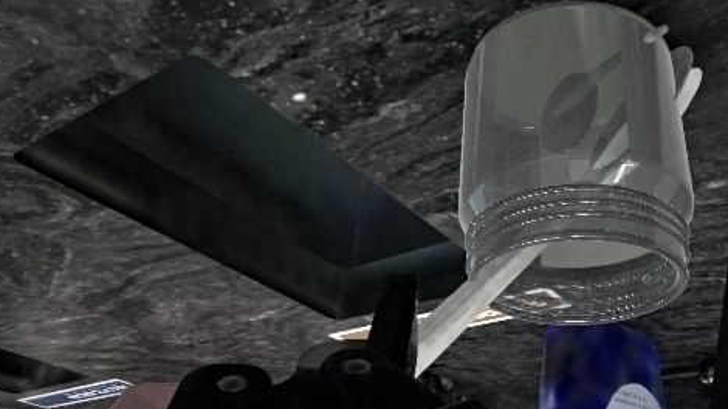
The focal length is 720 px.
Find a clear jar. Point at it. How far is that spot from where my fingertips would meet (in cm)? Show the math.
Where the fingertips would meet: at (604, 297), depth ≈ 17.1 cm
Clear jar: at (584, 149), depth ≈ 20.1 cm
Ahead = object depth - fingertip depth = 20.1 - 17.1 = 3.0 cm
Right of the fingertips ≈ 0.2 cm
Down from the fingertips ≈ -3.8 cm
Distance = √(ahead² + right² + down²) = √(3.0² + 0.2² + (-3.8)²) = 4.8 cm
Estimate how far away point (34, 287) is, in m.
0.488
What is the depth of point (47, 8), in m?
0.257
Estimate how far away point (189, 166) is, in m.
0.582
